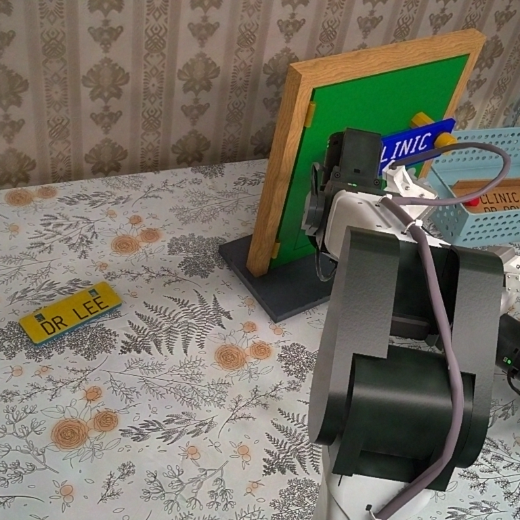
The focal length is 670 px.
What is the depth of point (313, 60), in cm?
73.1
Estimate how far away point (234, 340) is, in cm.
86.4
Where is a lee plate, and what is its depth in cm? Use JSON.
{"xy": [59, 324], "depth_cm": 82.8}
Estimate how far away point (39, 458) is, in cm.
71.1
